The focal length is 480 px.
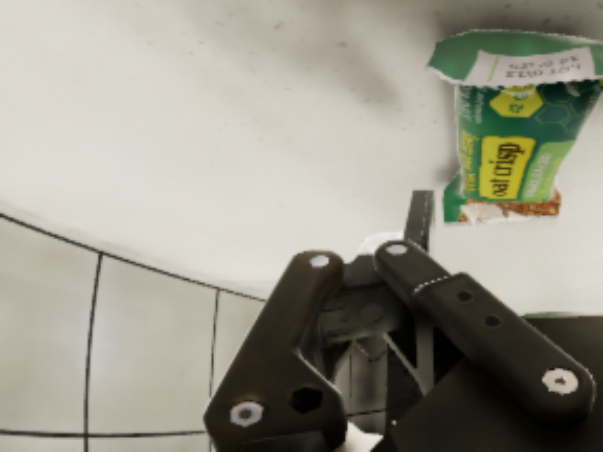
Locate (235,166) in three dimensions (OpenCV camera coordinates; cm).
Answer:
(-3.4, -2.9, 24.4)

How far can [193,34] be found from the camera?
143 mm

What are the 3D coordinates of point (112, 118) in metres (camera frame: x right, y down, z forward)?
(-0.088, -0.046, 0.206)

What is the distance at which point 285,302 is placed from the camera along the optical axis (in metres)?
0.10

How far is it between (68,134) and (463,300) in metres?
0.22

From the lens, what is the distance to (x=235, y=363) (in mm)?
87

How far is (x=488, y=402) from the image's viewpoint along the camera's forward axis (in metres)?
0.07

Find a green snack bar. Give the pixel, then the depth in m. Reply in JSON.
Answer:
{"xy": [501, 147], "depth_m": 0.142}

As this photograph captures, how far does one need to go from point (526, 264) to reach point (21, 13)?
1.344ft

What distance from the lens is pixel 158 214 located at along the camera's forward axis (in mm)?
348

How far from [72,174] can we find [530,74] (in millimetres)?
273

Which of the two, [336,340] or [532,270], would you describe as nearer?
[336,340]

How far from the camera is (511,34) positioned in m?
0.12

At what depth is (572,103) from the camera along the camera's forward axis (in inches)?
4.37

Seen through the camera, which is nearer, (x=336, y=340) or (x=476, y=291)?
(x=476, y=291)

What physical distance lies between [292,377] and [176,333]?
0.56m

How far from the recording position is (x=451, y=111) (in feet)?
0.55
